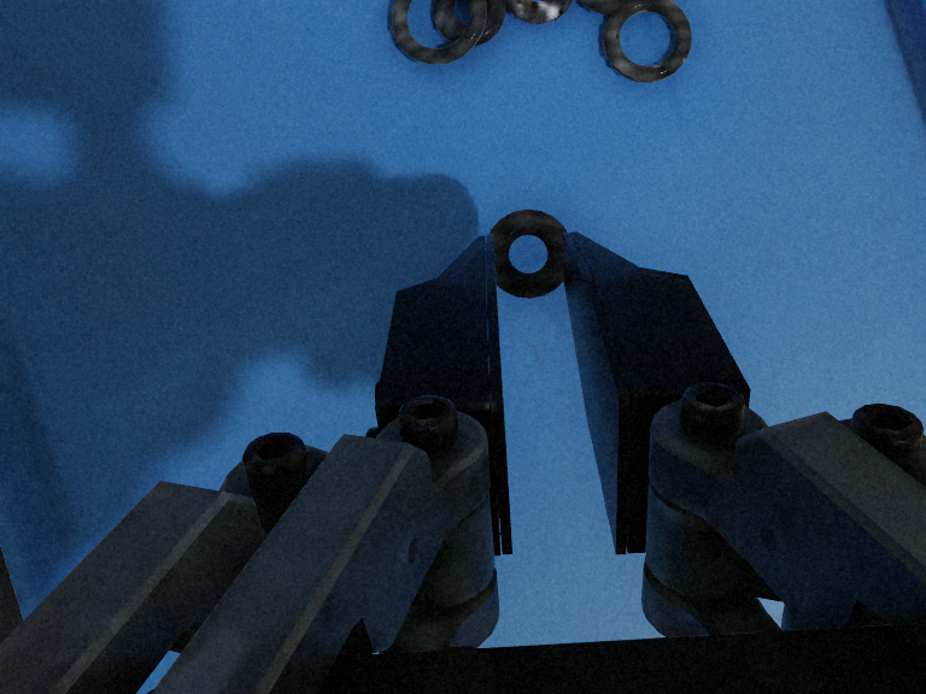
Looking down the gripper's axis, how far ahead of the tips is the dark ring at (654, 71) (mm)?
Counting only the direction the gripper points, the dark ring at (654, 71) is ahead of the jaw tips by 40 mm.
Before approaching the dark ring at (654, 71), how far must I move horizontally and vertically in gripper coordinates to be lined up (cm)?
In the gripper's frame, pointing the fingers straight at the dark ring at (654, 71) calls for a shift of 2.7 cm right and 2.1 cm up.
